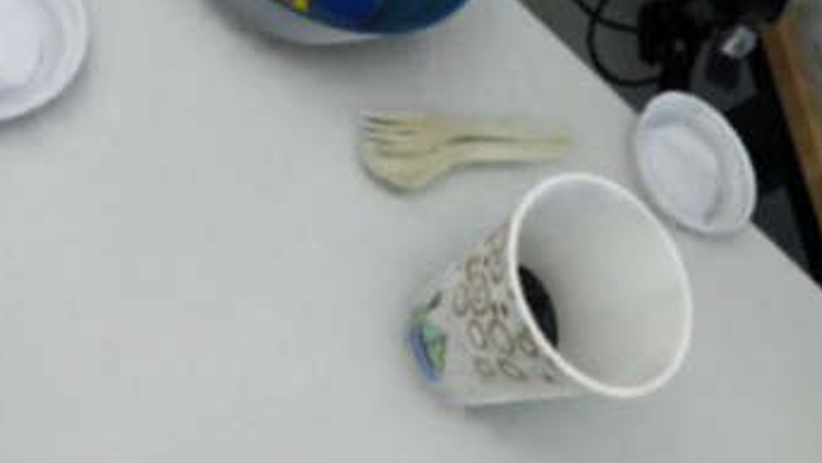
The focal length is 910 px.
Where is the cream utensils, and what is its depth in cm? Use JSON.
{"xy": [387, 166], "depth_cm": 46.7}
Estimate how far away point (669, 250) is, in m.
0.380
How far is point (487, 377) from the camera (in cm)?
37.8
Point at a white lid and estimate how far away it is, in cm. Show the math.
Pixel: (684, 152)
Edge pixels: (642, 115), (747, 220)
Apparent size = sqrt((747 - 642)**2 + (220 - 115)**2) = 148 px
Actual size ~ 9.1 cm
Distance = focal length * actual size / apparent size = 910 * 9.1 / 148 = 56.0 cm
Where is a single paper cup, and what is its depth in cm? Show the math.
Pixel: (621, 248)
Edge pixels: (419, 293), (687, 281)
Apparent size = sqrt((687 - 419)**2 + (293 - 281)**2) = 268 px
Actual size ~ 11.9 cm
Distance = focal length * actual size / apparent size = 910 * 11.9 / 268 = 40.4 cm
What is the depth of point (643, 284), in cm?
39.1
